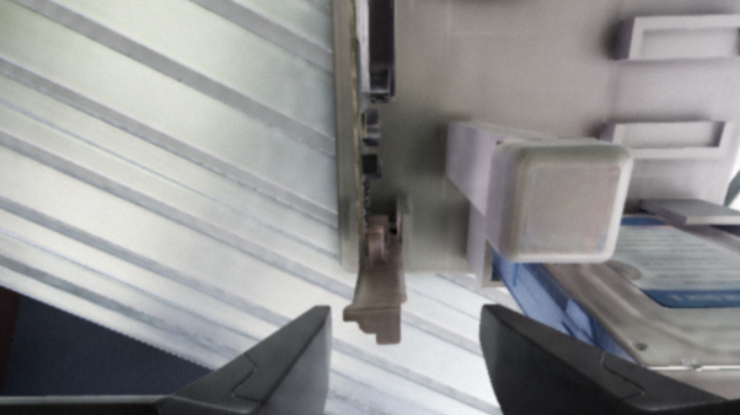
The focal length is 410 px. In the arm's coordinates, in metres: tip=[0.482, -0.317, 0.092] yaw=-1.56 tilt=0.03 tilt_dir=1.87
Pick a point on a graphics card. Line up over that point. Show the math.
Graphics card: pixel (369, 22)
Going straight down, the gripper lands at: (391, 203)
Offset right in the image ≈ -0.010 m
Offset up in the image ≈ 0.080 m
Image right, in the arm's axes = (cos(yaw), sin(yaw)) = (cos(-1.56), sin(-1.56)) = (0.011, -1.000)
Image up, in the arm's axes = (-sin(yaw), cos(yaw)) = (1.000, 0.011)
Move = offset right × image right + offset up × image up = -0.010 × (0.011, -1.000) + 0.080 × (1.000, 0.011) = (0.080, 0.011) m
Goal = tip + move = (0.482, -0.317) + (0.080, 0.011) = (0.562, -0.306) m
Length of the move = √(0.080² + 0.011²) = 0.081 m
Lined up before the move (within 0.02 m)? 0.081 ≥ 0.02, so no
